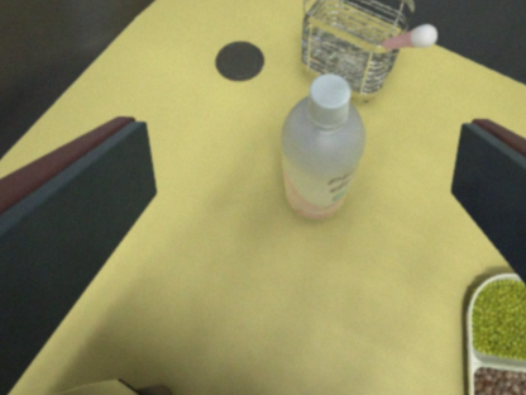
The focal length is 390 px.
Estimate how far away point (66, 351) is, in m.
0.35
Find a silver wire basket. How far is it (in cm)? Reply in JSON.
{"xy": [374, 70], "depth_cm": 48.0}
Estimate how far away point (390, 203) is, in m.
0.42
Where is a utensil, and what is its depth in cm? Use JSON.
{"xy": [429, 33], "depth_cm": 32.3}
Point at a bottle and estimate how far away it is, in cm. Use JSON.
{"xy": [314, 160], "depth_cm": 27.1}
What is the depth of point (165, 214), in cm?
40.2
